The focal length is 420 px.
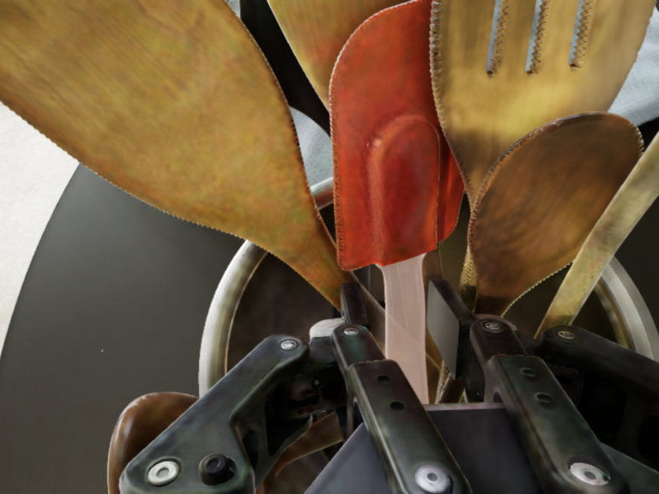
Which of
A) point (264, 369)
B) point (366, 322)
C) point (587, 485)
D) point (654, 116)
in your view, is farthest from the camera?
point (654, 116)

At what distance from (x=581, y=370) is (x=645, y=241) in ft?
0.787

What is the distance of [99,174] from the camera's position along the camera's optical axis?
123 millimetres

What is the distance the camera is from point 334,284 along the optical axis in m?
0.165

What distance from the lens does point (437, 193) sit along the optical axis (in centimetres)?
14.2

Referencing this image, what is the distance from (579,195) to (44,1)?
154 mm

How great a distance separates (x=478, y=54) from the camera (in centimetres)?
11.8

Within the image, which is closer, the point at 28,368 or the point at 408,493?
the point at 408,493

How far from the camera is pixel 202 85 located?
0.398ft

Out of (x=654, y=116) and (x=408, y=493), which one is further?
(x=654, y=116)

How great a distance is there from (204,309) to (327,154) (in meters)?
0.158

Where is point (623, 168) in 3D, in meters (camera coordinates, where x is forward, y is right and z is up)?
(0.120, 0.082, 0.022)

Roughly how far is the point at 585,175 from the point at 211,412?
0.394 feet

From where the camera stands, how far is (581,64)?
4.88 inches

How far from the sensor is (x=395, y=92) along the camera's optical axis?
0.407ft

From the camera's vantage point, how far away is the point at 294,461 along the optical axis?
191mm

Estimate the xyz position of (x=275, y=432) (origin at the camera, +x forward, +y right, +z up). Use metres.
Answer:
(0.116, -0.015, -0.051)
